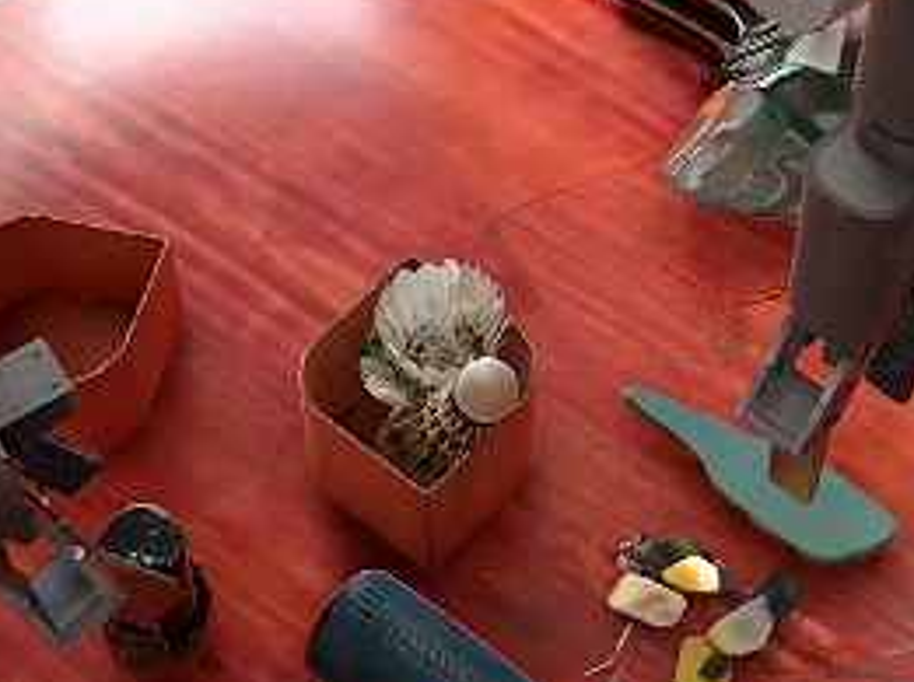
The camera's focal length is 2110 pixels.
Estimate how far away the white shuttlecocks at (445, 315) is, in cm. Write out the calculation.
Real span ≈ 7.6 cm
Endpoints: (361, 370), (496, 283)
Apparent span = √((496 − 361)² + (370 − 283)²) = 161 px
Depth = focal length × real span / apparent span = 2110 × 7.6 / 161 = 99.6 cm
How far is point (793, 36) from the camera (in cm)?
109.9
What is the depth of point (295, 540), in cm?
96.7
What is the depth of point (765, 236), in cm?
108.5
